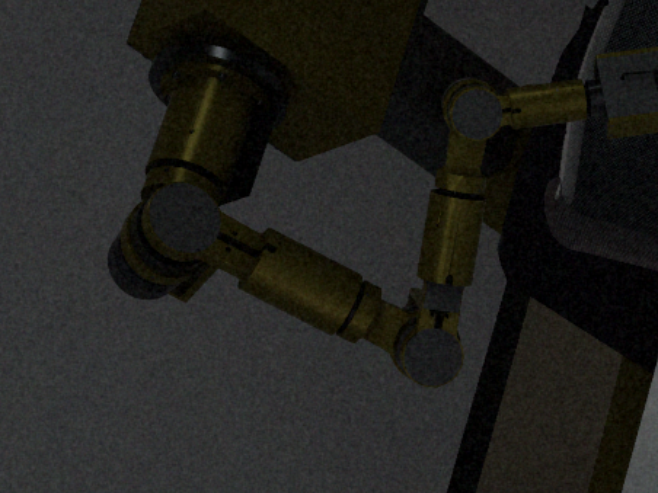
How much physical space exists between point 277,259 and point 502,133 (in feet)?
1.669

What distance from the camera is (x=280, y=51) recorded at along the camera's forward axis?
3.856 m

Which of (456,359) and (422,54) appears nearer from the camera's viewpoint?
(456,359)

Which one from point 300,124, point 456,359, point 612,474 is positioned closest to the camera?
point 456,359

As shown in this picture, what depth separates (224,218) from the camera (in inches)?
147.26

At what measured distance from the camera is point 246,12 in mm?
3834

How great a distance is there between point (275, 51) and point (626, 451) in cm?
96.0

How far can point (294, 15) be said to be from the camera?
3884mm

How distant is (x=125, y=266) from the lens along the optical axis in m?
3.786

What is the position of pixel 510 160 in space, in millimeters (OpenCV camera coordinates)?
(235, -111, 4100)

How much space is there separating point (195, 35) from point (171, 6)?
5.1 cm

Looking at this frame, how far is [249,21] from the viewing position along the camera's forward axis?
383.4cm

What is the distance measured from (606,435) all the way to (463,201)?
959 mm

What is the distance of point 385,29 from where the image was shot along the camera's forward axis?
156.62 inches

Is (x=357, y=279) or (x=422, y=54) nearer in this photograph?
(x=357, y=279)

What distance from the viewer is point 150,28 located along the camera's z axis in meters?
3.883

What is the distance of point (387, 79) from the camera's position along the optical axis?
13.003 feet

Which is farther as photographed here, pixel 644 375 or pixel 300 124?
pixel 644 375

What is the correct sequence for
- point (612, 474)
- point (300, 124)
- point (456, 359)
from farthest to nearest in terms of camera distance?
point (612, 474)
point (300, 124)
point (456, 359)

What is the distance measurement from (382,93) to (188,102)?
27.0cm

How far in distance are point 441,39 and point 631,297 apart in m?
0.417

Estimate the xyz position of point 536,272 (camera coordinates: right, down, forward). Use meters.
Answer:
(0.257, 0.032, 3.910)

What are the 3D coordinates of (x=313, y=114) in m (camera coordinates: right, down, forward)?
(-0.019, -0.165, 3.939)
